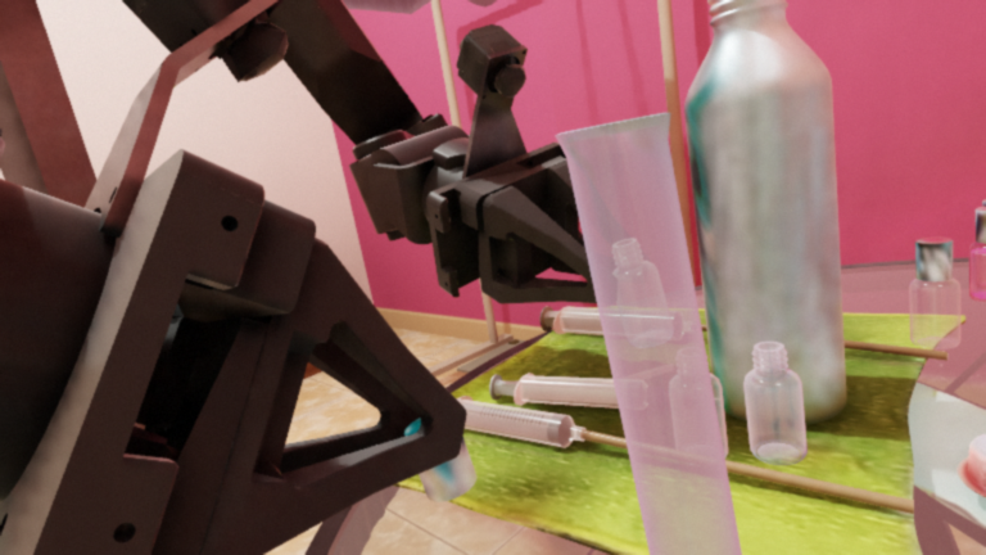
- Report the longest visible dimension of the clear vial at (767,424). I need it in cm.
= 5.3
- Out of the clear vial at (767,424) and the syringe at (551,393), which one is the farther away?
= syringe
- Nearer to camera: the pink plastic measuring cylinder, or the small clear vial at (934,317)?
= pink plastic measuring cylinder
